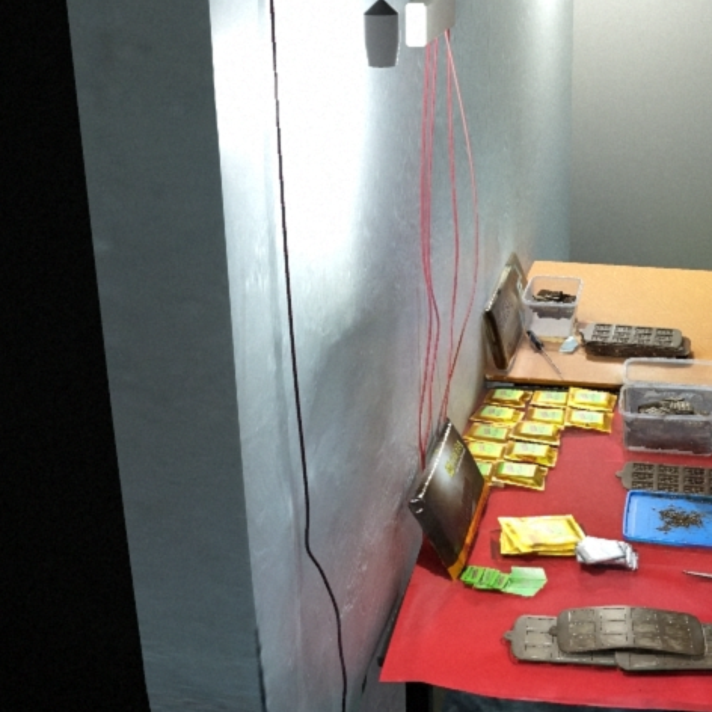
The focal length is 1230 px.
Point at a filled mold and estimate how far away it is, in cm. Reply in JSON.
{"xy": [596, 629], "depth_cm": 176.5}
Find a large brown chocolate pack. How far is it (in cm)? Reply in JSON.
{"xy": [453, 492], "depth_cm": 201.3}
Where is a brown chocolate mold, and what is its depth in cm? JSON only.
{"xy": [696, 484], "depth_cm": 219.1}
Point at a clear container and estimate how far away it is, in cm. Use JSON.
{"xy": [693, 441], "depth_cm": 228.4}
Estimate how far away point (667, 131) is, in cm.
404.9
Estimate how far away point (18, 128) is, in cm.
164.4
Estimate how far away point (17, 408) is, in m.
1.801
